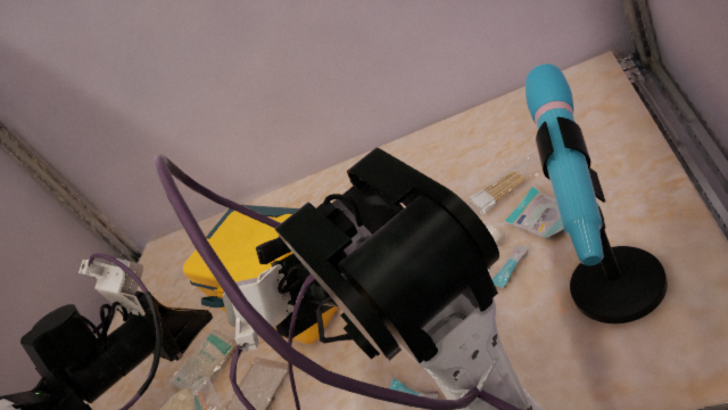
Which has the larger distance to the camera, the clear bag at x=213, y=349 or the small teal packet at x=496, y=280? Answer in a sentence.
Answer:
Of the clear bag at x=213, y=349 and the small teal packet at x=496, y=280, the more distant from the viewpoint is the clear bag.
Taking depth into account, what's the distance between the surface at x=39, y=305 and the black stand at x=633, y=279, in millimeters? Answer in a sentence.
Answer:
The segment joining the surface at x=39, y=305 and the black stand at x=633, y=279 has a length of 1106 mm.
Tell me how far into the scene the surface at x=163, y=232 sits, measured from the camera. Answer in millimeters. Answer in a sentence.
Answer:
The camera depth at the surface at x=163, y=232 is 1468 mm.
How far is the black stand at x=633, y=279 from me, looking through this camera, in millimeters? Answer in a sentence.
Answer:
Looking through the camera, the black stand at x=633, y=279 is about 725 mm away.
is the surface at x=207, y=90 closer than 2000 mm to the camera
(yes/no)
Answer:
Yes
